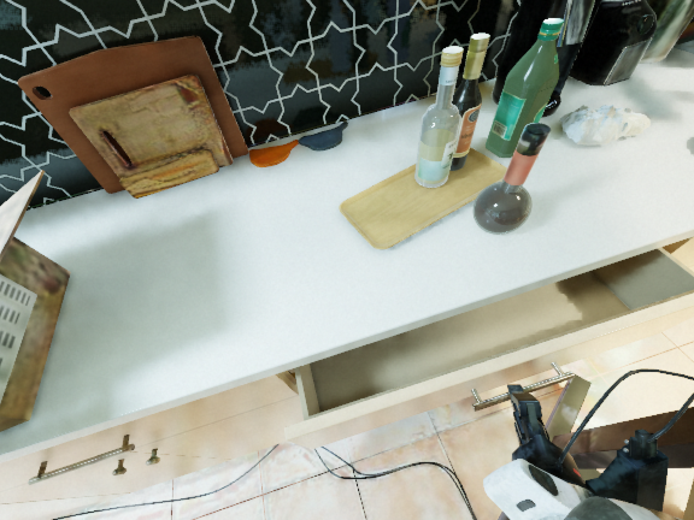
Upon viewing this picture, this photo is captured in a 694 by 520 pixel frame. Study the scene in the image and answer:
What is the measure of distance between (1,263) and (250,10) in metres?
0.677

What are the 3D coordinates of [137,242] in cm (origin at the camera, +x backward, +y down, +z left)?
(-62.8, -4.1, 48.5)

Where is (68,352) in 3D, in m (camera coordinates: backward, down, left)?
(-0.480, 0.164, 0.502)

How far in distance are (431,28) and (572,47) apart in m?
0.324

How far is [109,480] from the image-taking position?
0.782 m

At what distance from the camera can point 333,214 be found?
622 mm

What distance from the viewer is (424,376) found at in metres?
0.644

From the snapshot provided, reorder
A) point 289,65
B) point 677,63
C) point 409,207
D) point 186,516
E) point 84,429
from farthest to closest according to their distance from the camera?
point 186,516 > point 677,63 > point 289,65 > point 409,207 > point 84,429

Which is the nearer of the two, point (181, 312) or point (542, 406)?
point (181, 312)

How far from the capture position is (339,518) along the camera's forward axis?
1035 mm

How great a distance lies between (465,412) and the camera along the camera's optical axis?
120.6 centimetres

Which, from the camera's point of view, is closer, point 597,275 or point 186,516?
point 597,275

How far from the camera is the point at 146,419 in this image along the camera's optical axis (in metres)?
0.493

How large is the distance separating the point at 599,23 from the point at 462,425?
1.332 metres

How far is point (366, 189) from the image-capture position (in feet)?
2.098

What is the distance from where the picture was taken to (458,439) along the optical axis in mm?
1152

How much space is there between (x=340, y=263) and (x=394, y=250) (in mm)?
105
